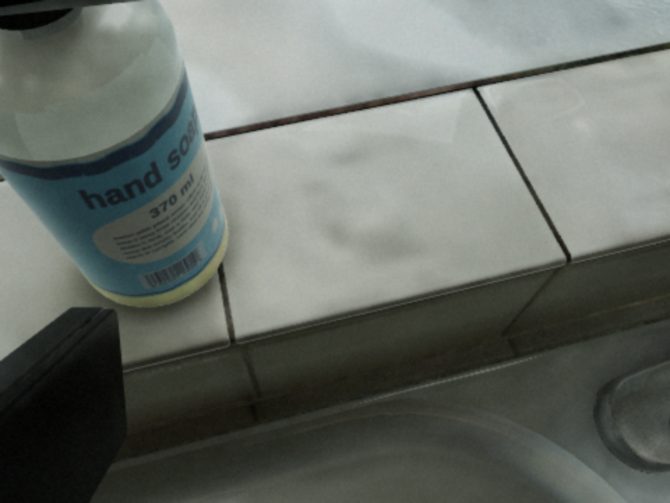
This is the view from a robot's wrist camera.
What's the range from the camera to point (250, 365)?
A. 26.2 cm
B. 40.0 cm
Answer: A.
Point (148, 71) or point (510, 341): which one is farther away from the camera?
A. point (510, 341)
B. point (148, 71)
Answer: A.
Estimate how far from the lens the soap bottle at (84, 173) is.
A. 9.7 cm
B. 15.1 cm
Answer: B.
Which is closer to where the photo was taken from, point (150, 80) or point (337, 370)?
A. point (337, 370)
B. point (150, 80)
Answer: B.
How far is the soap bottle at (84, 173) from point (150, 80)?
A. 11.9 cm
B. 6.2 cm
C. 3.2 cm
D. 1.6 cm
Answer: C.
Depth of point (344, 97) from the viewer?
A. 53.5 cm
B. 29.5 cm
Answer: B.
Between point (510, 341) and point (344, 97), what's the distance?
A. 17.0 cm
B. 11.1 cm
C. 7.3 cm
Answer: A.
